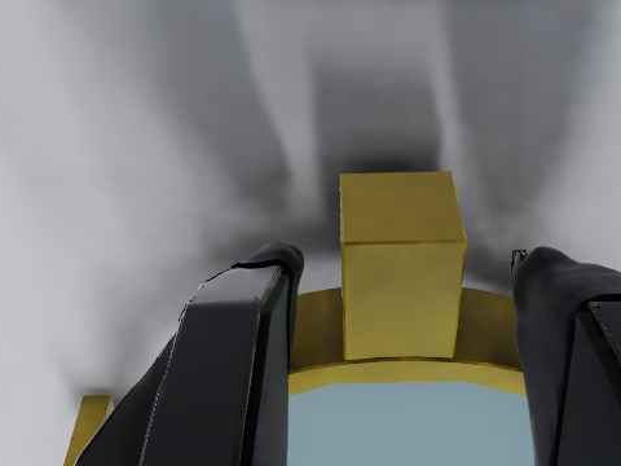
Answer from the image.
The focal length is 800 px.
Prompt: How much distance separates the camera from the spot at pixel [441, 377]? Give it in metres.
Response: 0.102 m

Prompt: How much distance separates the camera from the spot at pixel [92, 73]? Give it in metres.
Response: 0.103 m

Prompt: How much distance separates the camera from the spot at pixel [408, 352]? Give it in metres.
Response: 0.100 m

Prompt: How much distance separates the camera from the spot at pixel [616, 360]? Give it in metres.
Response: 0.066 m

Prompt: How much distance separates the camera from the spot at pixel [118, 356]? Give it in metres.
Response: 0.139 m

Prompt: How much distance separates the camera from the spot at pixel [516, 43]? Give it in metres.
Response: 0.092 m

